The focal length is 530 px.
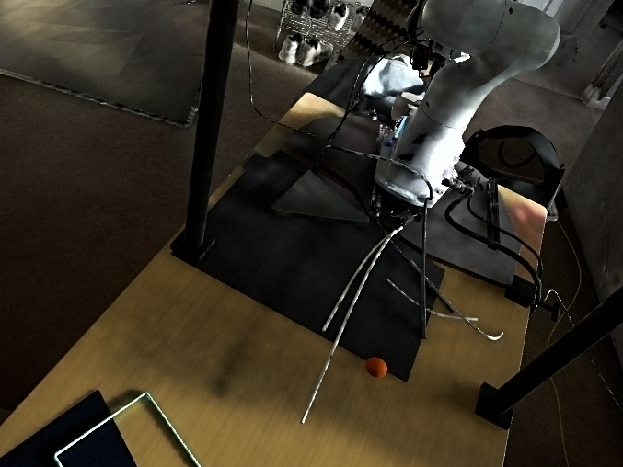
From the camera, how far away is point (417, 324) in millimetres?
991

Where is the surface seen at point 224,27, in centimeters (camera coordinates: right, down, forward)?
(-10.4, -24.8, 64.0)

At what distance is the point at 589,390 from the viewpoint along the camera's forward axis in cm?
193.8

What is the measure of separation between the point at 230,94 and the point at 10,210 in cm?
112.9

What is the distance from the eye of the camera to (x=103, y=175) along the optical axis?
201.9 cm

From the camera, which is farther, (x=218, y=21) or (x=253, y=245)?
(x=253, y=245)

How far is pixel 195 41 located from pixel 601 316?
8.274ft

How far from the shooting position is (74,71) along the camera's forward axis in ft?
7.74

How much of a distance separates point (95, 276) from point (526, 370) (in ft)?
4.54

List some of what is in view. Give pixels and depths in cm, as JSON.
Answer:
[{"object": "dark grey slab", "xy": [295, 204], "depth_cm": 108.8}]

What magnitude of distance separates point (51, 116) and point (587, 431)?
2321 mm

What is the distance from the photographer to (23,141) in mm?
2029

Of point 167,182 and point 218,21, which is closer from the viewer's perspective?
point 218,21

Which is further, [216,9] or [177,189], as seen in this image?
[177,189]

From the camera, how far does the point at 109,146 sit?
212.3cm

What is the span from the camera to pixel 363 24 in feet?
6.51

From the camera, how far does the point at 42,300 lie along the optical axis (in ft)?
5.37

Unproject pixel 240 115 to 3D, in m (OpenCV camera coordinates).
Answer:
(-0.326, -0.544, 2.453)
